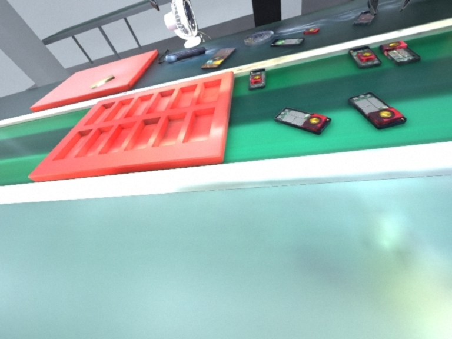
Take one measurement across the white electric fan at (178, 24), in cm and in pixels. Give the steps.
Physical size ~ 14.9 cm
Opposite edges: (167, 27), (195, 20)
Size in pixels = sqrt((195 - 167)**2 + (27 - 20)**2) = 29 px
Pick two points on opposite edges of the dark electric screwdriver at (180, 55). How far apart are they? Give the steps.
Physical size ~ 21.0 cm
Opposite edges: (164, 60), (209, 48)
Size in pixels = sqrt((209 - 164)**2 + (60 - 48)**2) = 47 px
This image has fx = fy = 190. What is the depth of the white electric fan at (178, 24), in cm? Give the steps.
Depth = focal length * physical size / size in pixels = 190 * 14.9 / 29 = 97.6 cm
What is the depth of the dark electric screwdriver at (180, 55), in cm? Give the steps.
Depth = focal length * physical size / size in pixels = 190 * 21.0 / 47 = 84.9 cm
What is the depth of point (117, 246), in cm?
33.5
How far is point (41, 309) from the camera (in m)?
0.297
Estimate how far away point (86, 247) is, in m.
0.350
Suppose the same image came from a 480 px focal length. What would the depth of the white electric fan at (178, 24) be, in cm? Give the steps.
Depth = focal length * physical size / size in pixels = 480 * 14.9 / 29 = 246.6 cm
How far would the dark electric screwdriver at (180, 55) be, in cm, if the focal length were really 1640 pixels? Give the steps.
Depth = focal length * physical size / size in pixels = 1640 * 21.0 / 47 = 732.8 cm
